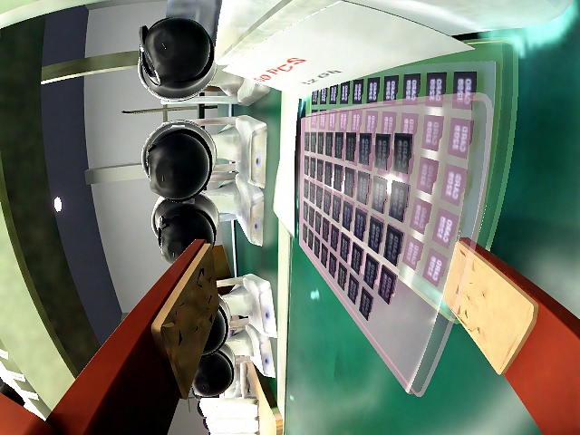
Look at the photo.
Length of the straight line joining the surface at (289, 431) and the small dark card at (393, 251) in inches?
19.2 inches
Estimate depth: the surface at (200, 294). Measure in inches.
2.6 inches
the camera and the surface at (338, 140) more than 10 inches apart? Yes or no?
No
